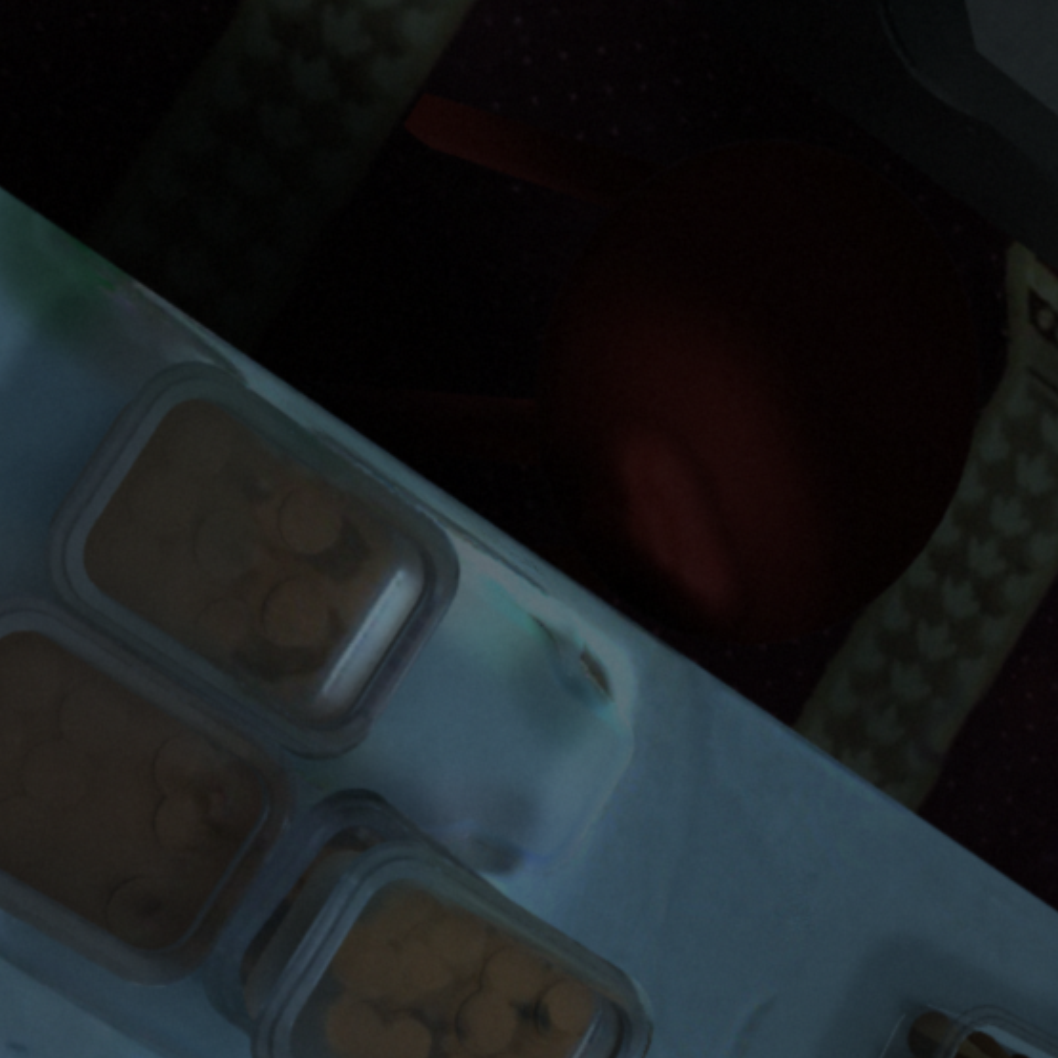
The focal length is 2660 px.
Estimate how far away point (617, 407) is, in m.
1.270
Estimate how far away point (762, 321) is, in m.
1.297
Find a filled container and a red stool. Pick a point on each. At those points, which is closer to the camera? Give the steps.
Filled container: pixel (77, 829), depth ≈ 75.7 cm
Red stool: pixel (785, 438), depth ≈ 131.2 cm
Depths: 75.7 < 131.2
Closer: filled container
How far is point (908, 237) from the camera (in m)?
1.325
